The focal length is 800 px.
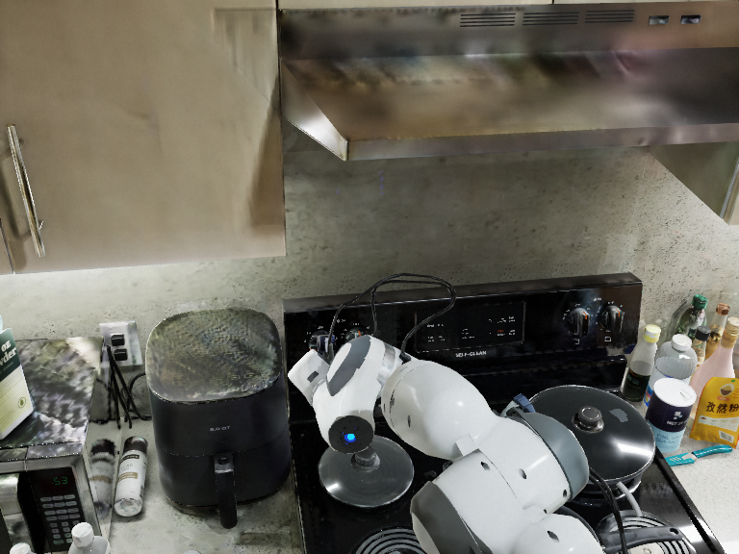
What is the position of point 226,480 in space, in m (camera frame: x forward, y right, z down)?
(1.459, -0.262, 0.373)

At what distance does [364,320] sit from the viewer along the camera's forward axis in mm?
1592

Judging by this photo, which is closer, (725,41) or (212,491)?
(725,41)

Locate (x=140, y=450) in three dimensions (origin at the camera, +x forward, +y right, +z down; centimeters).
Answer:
(163.6, -47.2, 35.7)

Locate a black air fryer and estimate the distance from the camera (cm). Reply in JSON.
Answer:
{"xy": [240, 433], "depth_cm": 147.4}

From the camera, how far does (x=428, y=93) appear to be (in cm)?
107.9

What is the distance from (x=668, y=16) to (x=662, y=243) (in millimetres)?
730

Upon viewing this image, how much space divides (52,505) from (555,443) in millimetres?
905

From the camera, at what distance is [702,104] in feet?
3.676

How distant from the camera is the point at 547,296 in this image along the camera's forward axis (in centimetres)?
164.8

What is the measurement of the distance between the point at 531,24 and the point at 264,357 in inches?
30.35

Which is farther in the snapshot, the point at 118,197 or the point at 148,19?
the point at 118,197

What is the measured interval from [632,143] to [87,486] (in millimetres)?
1032

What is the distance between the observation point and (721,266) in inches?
72.54

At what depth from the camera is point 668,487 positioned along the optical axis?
1.588 m

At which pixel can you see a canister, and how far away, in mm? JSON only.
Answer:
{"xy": [667, 399], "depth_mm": 1671}

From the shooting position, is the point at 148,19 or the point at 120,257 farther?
the point at 120,257

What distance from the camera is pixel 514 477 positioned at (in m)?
0.872

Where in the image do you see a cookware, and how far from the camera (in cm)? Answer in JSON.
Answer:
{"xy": [390, 468], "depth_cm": 155.7}

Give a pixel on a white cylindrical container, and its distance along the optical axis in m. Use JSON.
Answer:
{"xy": [127, 506], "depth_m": 1.547}

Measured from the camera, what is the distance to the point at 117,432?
1.657 meters
